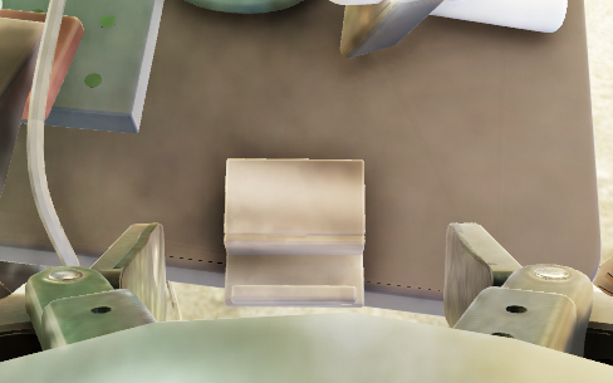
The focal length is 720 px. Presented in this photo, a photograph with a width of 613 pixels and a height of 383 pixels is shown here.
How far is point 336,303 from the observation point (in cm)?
21.8

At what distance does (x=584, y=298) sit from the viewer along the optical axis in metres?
0.10

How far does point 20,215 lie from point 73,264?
0.03m

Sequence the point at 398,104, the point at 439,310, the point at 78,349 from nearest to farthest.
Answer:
the point at 78,349 → the point at 439,310 → the point at 398,104

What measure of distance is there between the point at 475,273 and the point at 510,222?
4.53 inches

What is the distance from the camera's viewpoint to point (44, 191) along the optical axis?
207mm

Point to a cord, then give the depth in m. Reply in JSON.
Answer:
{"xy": [37, 118], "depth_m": 0.209}

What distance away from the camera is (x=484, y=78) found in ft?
0.86

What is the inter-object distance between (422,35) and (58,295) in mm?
201

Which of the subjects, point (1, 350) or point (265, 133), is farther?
point (265, 133)

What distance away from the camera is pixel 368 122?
0.834ft

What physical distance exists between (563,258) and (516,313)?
160 millimetres

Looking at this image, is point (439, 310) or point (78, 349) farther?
point (439, 310)

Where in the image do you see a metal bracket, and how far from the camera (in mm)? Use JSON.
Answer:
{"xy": [318, 251], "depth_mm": 223}

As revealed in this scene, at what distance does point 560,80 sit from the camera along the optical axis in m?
0.26

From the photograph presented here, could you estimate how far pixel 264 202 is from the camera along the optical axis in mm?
220

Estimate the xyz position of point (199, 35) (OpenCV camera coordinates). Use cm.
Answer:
(-4.1, -5.9, 27.1)

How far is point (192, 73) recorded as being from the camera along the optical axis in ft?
0.86

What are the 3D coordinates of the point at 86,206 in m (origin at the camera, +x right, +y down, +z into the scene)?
(-0.073, 0.005, 0.239)
